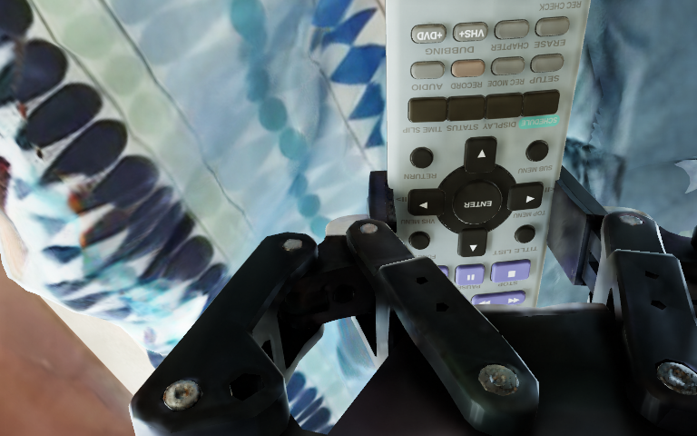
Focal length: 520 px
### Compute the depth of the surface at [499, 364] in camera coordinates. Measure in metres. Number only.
0.078

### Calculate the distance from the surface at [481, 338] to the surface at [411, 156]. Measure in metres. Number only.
0.071

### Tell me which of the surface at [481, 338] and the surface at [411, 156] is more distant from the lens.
surface at [411, 156]

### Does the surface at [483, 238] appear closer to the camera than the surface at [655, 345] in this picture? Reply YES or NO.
NO.

